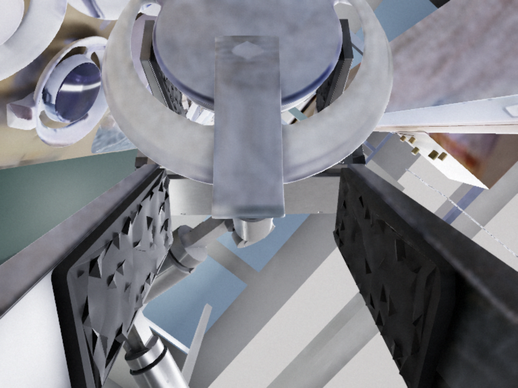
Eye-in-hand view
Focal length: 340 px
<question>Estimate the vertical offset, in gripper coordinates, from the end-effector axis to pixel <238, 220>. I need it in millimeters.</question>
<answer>Down by 105 millimeters.</answer>
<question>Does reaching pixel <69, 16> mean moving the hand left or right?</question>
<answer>Left.</answer>
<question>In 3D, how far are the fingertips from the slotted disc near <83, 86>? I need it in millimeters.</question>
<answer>Approx. 368 millimeters.</answer>
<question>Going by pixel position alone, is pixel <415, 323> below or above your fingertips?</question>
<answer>Below.</answer>
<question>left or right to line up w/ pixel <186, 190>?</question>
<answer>Left.</answer>
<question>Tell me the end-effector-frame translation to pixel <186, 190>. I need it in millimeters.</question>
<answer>Left by 51 millimeters, down by 48 millimeters, forward by 157 millimeters.</answer>
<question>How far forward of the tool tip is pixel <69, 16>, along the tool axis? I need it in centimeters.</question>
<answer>Approx. 28.2 centimeters.</answer>
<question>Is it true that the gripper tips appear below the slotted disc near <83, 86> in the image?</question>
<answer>Yep.</answer>
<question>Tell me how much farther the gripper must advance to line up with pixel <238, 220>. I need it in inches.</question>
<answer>Approx. 9.0 inches.</answer>
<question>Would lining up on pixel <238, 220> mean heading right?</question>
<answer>Nope.</answer>
